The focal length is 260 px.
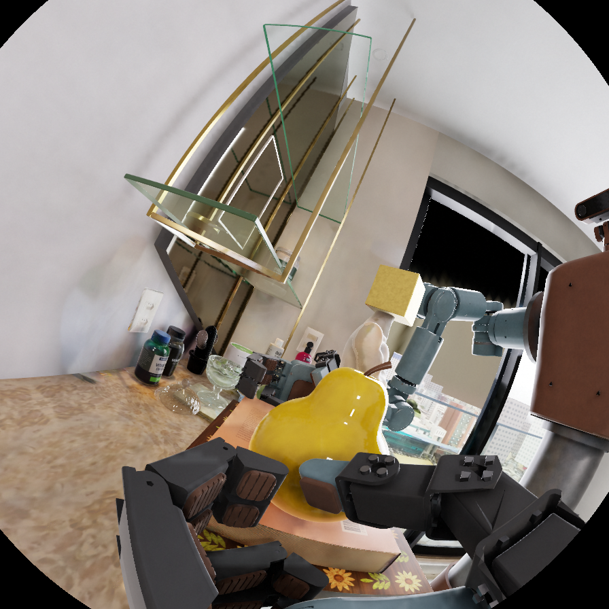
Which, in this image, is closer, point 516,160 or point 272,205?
point 272,205

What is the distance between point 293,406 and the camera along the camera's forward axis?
15.6 centimetres

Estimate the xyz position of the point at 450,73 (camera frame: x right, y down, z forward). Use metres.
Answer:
(0.756, -1.122, 0.772)

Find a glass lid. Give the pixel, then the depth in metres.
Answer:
(175, 397), 0.518 metres

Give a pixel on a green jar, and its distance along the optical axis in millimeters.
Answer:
(150, 354), 542 millimeters

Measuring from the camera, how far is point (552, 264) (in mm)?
1110

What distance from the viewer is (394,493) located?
0.071 meters

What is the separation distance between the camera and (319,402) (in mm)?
151

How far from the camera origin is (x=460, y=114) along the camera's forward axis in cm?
99.4

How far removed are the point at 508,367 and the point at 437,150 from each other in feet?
4.240

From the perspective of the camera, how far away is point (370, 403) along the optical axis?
143 millimetres

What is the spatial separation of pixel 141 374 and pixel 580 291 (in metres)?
0.931

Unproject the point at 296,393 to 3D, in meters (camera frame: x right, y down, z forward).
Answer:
(-0.013, 0.146, 0.412)

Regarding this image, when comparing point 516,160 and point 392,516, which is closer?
point 392,516

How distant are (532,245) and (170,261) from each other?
182.4cm

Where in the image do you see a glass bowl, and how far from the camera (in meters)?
(217, 372), 0.609 meters

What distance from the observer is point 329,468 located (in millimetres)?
98

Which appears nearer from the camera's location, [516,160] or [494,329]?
[494,329]

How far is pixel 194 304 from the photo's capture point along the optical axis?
28.17 inches

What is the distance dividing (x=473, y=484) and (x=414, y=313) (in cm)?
22.2
